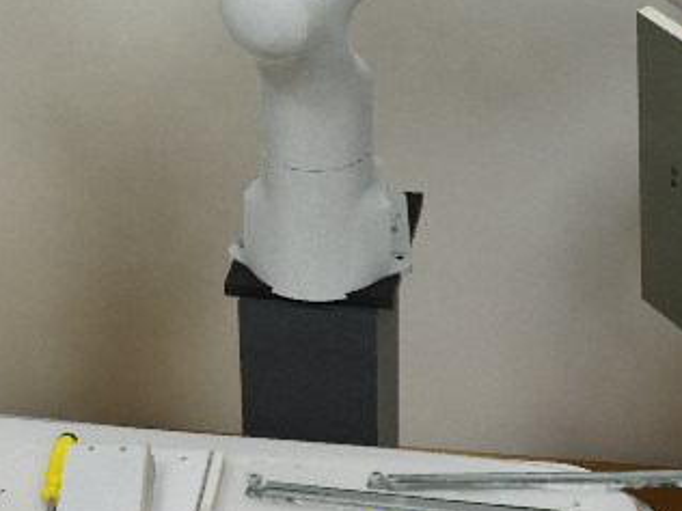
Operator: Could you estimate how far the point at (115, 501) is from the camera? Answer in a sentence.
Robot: As far as I can tell, the point at (115, 501) is 2.73 m from the camera.
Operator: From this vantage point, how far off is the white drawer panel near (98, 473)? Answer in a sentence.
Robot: The camera is separated from the white drawer panel near (98, 473) by 2.76 m.
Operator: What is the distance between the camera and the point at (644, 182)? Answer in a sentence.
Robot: The point at (644, 182) has a depth from the camera of 2.86 m.
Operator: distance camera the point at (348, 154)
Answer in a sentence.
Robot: From the lens, the point at (348, 154) is about 2.85 m away.
